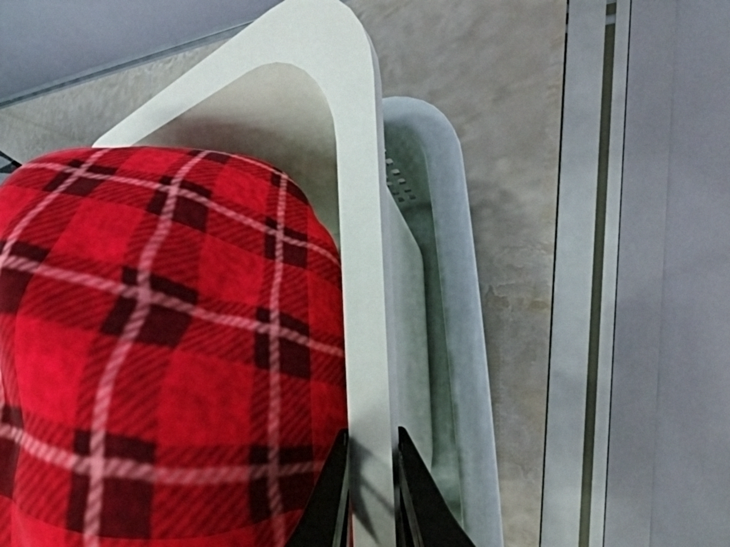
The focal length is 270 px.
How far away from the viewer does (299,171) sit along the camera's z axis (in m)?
0.174

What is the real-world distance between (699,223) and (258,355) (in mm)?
297

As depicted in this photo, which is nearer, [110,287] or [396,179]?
[110,287]

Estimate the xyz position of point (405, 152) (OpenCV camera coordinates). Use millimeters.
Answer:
(26, -79, 180)

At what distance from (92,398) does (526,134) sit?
32.2cm

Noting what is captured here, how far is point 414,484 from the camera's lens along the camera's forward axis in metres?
0.063

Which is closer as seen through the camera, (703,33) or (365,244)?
(365,244)

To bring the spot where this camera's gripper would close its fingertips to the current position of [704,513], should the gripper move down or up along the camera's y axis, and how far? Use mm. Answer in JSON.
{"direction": "down", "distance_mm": 101}

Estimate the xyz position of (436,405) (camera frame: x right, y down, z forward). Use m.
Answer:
(0.063, 0.117, 0.242)

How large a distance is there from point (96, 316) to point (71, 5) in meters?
0.608

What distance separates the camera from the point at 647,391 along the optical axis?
228mm

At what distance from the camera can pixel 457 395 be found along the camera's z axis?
5.33 inches

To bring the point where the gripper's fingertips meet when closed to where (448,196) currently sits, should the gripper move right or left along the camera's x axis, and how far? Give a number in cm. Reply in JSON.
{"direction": "right", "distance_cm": 4.0}

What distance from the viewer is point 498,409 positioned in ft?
0.831

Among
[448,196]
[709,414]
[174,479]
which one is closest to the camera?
[174,479]

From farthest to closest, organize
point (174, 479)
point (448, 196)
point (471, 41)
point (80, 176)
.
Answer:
1. point (471, 41)
2. point (448, 196)
3. point (80, 176)
4. point (174, 479)

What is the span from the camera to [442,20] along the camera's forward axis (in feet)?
0.916

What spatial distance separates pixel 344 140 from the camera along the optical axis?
0.084m

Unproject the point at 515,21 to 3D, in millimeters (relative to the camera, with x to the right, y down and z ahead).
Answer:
(141, -236, 257)

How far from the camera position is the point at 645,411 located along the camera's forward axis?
22.8 cm

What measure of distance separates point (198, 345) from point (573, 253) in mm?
293

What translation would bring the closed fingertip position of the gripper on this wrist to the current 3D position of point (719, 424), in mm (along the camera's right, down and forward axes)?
(219, 40, 81)

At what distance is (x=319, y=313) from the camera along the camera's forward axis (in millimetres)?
103

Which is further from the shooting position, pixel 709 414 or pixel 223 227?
pixel 709 414

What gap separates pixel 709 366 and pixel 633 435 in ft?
0.295

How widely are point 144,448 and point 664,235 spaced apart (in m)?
0.346

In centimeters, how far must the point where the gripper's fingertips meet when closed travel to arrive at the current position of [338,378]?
2.3
